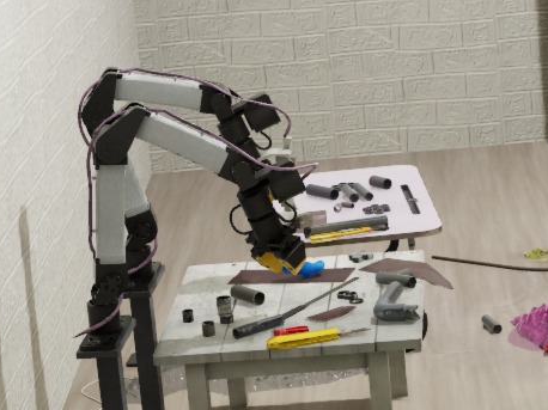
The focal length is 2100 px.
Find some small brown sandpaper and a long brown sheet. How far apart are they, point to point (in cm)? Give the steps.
Small brown sandpaper: at (335, 314), depth ~ 410.0 cm
Long brown sheet: at (262, 276), depth ~ 444.3 cm
Offset across the image ~ 15.6 cm
Depth offset = 444.3 - 410.0 = 34.3 cm
Total distance = sqrt(offset across the image**2 + depth offset**2) = sqrt(15.6**2 + 34.3**2) = 37.7 cm
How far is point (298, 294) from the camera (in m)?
4.29
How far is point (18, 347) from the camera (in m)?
4.20
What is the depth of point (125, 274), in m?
4.03
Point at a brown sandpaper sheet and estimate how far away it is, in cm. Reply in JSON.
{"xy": [430, 276], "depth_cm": 435.2}
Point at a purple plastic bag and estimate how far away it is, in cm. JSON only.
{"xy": [533, 331], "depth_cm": 486.4}
